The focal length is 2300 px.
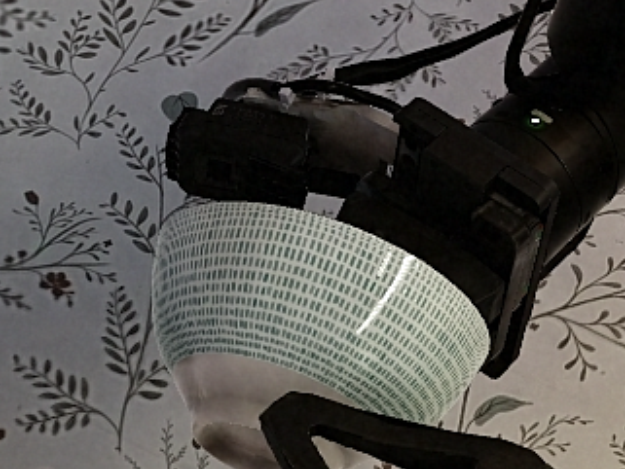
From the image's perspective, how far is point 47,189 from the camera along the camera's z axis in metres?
1.096

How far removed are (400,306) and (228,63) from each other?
1.536ft

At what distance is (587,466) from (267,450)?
0.324 m

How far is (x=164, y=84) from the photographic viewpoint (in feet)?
3.736

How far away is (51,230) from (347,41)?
0.188 metres

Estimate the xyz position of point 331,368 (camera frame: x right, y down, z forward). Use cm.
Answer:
(0.6, 4.1, 69.8)

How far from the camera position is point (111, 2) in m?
1.168

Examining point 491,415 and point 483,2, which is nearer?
point 491,415

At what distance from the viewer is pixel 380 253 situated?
698 millimetres

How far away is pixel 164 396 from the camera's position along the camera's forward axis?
103.2 cm

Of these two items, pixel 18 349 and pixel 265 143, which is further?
pixel 18 349

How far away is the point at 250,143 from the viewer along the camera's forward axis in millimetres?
838

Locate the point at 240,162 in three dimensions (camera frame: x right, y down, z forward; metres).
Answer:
(-0.026, -0.026, 0.844)

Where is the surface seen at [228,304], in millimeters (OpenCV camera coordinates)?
(-26, 21, 702)

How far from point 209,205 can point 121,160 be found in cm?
39.9

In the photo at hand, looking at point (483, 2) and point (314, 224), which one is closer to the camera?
point (314, 224)

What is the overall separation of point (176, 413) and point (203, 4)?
0.244m

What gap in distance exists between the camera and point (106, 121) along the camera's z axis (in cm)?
112.3

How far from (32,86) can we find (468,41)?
287 millimetres

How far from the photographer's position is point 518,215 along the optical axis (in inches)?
31.10

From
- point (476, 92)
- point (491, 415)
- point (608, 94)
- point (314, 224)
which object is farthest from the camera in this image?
point (476, 92)

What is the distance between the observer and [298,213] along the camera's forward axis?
0.700 m

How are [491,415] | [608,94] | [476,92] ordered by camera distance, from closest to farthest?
[608,94]
[491,415]
[476,92]
